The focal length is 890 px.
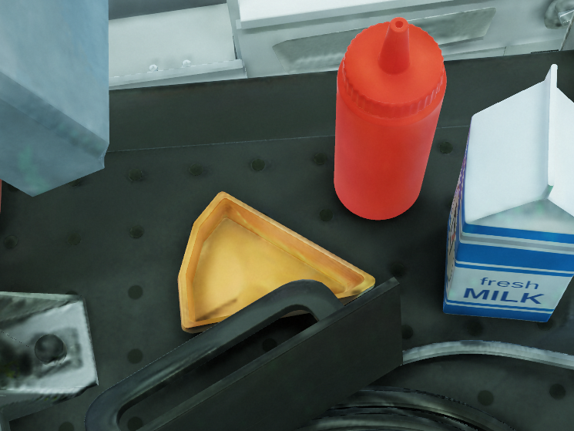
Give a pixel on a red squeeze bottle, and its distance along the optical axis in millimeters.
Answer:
(370, 159), 303 millimeters

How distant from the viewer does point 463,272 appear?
0.977 ft

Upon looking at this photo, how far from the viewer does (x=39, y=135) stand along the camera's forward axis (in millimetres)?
147

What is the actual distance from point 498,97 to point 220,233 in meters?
0.138

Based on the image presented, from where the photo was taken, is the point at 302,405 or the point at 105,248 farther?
the point at 105,248

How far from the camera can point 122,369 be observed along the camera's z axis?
331 mm

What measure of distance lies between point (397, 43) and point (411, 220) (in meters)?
0.105

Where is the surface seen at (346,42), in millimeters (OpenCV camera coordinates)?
(52, -152, 790)

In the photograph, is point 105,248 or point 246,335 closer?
point 246,335

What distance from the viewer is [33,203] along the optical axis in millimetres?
363

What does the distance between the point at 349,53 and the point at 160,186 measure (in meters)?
0.117

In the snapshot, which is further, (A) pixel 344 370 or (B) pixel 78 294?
(B) pixel 78 294

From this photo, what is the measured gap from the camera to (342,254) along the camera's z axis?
34.7cm

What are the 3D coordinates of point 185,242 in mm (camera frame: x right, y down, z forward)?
(-40, 11, 352)

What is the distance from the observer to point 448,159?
1.190ft

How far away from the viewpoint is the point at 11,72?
0.137m

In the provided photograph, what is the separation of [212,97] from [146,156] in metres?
0.046

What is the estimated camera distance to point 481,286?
0.305 m
